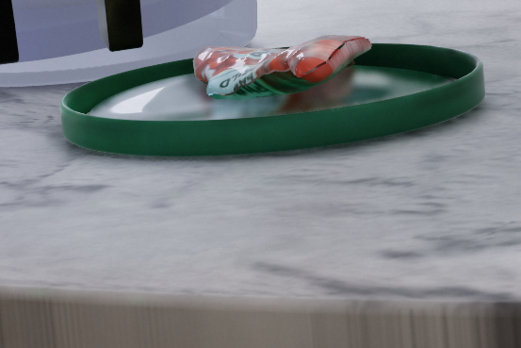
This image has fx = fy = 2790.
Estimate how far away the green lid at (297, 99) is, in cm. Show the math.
Real size ≈ 8.5 cm
Edges: (61, 118), (485, 85)
Apparent size = √((485 − 61)² + (118 − 85)²) = 425 px
Depth = focal length × real size ÷ apparent size = 2790 × 8.5 ÷ 425 = 55.8 cm
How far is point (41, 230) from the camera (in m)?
0.487
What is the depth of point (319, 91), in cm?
57.2
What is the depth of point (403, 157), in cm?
51.9
